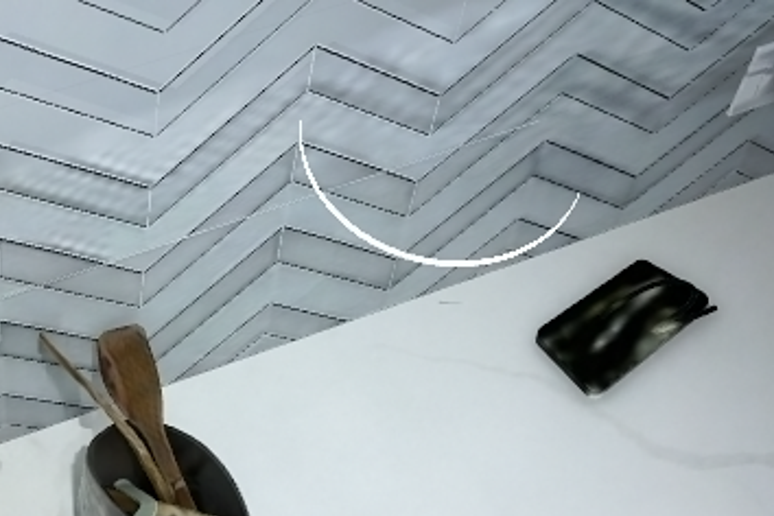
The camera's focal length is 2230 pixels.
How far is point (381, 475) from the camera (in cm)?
237.7
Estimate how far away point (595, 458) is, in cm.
241.7
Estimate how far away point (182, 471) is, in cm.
226.5
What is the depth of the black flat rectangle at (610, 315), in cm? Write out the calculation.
True span ≈ 9.8 cm
Edge pixels: (591, 291), (645, 358)
Span in the image = √((645 - 591)² + (358 - 291)²) = 86 px
Depth = focal length × true span / span in the image = 2230 × 9.8 / 86 = 254.1 cm
